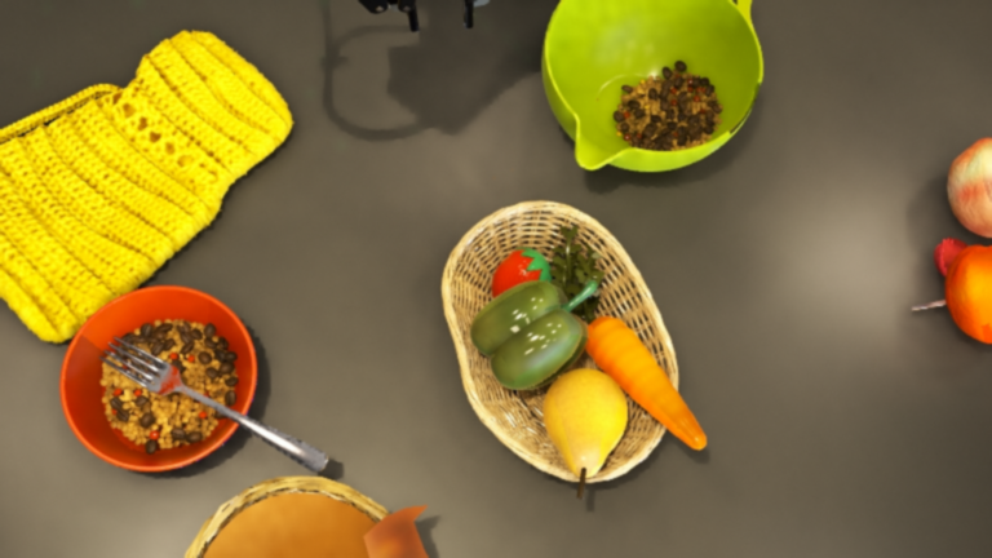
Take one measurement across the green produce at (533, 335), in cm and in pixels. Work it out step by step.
Actual size: about 9.3 cm
Opposite edges: (470, 335), (588, 335)
Size in pixels = 588 - 470 = 118 px
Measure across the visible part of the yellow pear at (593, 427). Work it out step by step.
Actual size: about 6.3 cm
Opposite edges: (554, 445), (627, 412)
Size in pixels = sqrt((627 - 554)^2 + (445 - 412)^2) = 80 px
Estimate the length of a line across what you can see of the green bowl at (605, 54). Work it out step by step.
Actual size: about 18.6 cm
Opposite edges: (544, 85), (759, 85)
Size in pixels = 759 - 544 = 215 px
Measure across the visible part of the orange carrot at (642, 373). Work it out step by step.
Actual size: about 3.4 cm
Opposite edges: (623, 390), (657, 362)
Size in pixels = sqrt((657 - 623)^2 + (390 - 362)^2) = 44 px
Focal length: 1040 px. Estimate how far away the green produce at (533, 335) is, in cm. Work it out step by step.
Depth = focal length * actual size / size in pixels = 1040 * 9.3 / 118 = 82.0 cm
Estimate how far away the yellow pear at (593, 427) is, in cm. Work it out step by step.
Depth = focal length * actual size / size in pixels = 1040 * 6.3 / 80 = 81.9 cm
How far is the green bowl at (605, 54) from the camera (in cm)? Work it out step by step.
Depth = focal length * actual size / size in pixels = 1040 * 18.6 / 215 = 90.0 cm
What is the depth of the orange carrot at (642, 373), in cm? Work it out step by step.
Depth = focal length * actual size / size in pixels = 1040 * 3.4 / 44 = 80.4 cm
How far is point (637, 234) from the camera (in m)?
0.909
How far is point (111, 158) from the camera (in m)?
0.865
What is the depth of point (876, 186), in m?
0.948
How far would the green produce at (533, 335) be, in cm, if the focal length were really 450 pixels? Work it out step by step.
Depth = focal length * actual size / size in pixels = 450 * 9.3 / 118 = 35.5 cm
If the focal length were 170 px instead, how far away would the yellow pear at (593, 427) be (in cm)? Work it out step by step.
Depth = focal length * actual size / size in pixels = 170 * 6.3 / 80 = 13.4 cm
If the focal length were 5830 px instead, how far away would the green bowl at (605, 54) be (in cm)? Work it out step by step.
Depth = focal length * actual size / size in pixels = 5830 * 18.6 / 215 = 504.4 cm
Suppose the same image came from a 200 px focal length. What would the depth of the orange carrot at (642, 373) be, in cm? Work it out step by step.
Depth = focal length * actual size / size in pixels = 200 * 3.4 / 44 = 15.5 cm
